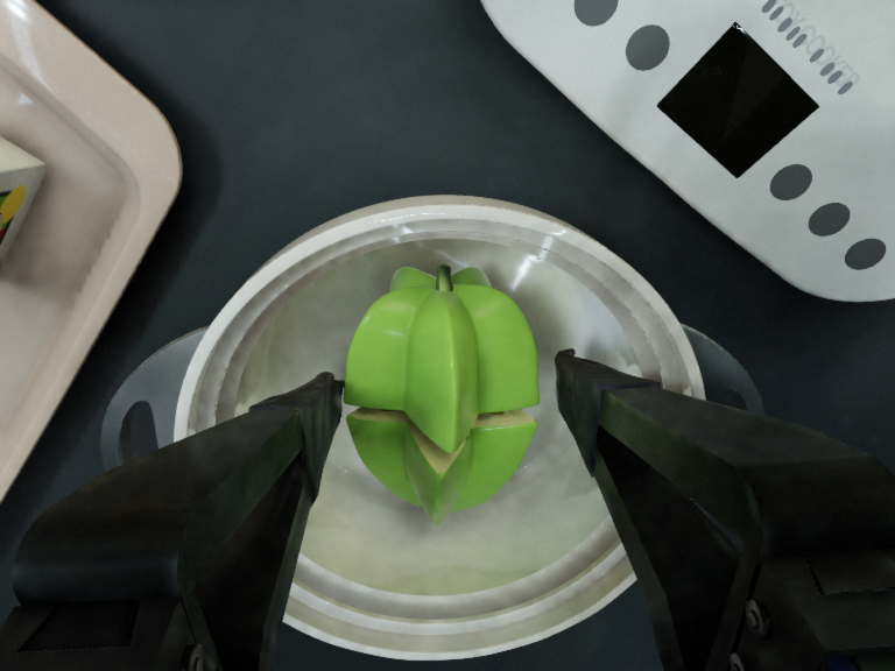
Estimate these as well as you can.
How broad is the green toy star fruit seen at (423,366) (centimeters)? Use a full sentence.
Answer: The green toy star fruit seen at (423,366) is roughly 4.8 cm across.
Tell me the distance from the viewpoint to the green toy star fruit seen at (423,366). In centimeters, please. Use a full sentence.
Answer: In camera coordinates, the green toy star fruit seen at (423,366) has a depth of 12.9 cm.
